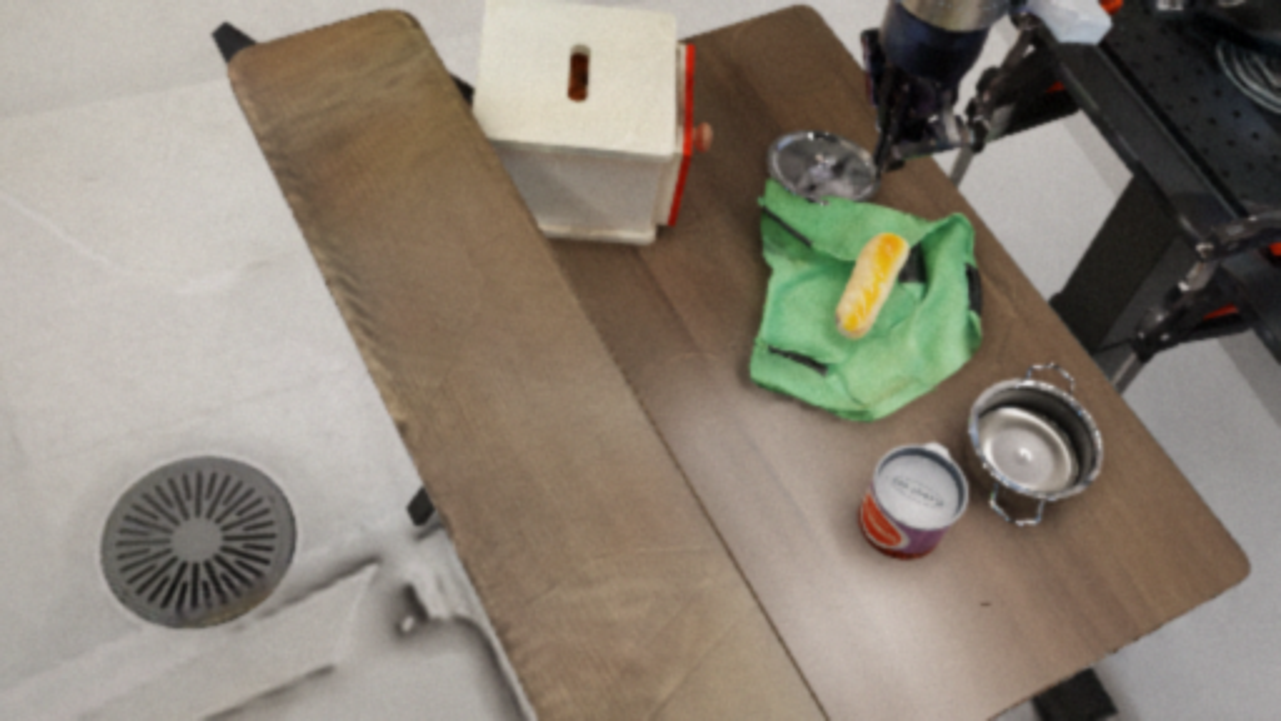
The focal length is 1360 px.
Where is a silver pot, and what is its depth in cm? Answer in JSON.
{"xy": [1059, 436], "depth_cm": 103.4}
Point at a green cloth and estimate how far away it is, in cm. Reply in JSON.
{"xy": [939, 334], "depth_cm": 106.9}
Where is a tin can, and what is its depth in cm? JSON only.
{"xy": [914, 514], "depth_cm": 93.4}
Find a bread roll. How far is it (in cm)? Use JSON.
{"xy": [854, 321], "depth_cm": 103.1}
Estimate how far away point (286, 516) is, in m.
1.689
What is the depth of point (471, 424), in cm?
83.7
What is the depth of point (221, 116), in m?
2.028
